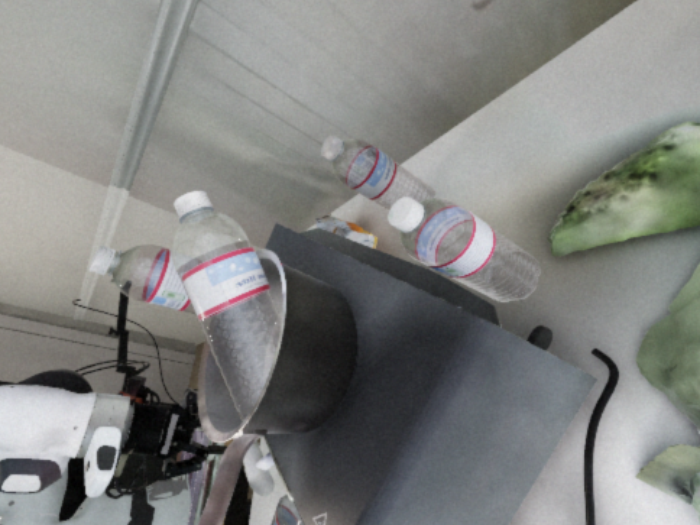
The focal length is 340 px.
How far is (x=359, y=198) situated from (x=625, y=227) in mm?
460

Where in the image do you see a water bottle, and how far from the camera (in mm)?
(501, 261), 350 mm

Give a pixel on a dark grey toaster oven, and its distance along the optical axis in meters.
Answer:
(362,488), 0.222 meters

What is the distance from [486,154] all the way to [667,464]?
0.39m

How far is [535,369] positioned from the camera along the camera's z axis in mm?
252

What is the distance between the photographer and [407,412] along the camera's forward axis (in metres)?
0.22

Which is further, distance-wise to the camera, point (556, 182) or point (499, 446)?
point (556, 182)

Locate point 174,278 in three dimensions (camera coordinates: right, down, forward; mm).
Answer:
(-185, 17, 336)

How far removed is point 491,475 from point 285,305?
205 millimetres

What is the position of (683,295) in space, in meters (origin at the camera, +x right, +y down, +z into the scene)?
(0.258, 0.029, 0.305)

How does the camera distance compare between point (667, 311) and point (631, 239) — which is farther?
point (631, 239)

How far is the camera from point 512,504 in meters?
0.30

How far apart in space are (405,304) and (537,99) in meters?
0.39

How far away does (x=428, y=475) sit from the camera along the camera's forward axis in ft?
0.73

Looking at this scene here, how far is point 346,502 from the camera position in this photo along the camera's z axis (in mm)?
226

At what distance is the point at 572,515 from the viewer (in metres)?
0.30

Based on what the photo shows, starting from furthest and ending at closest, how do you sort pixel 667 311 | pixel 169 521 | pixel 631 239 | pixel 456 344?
pixel 169 521 → pixel 631 239 → pixel 667 311 → pixel 456 344

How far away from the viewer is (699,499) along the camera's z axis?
0.781 feet

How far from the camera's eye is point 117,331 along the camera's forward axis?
41.36 inches

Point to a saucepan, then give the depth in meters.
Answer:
[305, 359], 0.225 meters
